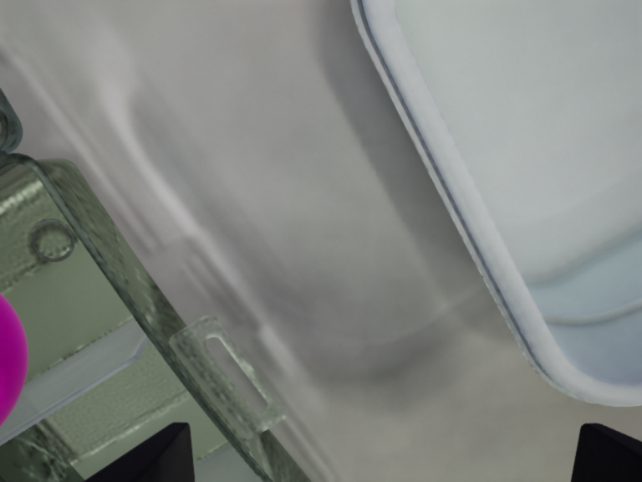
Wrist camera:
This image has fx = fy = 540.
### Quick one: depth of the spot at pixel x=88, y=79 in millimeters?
I'd estimate 180 millimeters.

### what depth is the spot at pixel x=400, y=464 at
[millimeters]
I'd say 233 millimeters.

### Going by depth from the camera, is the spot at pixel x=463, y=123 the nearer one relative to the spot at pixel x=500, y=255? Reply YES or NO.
NO

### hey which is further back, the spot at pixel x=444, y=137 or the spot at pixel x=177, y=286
That would be the spot at pixel x=177, y=286.

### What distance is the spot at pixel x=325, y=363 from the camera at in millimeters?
About 217 millimeters.

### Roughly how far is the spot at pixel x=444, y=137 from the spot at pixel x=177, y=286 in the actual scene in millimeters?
Approximately 118 millimeters.

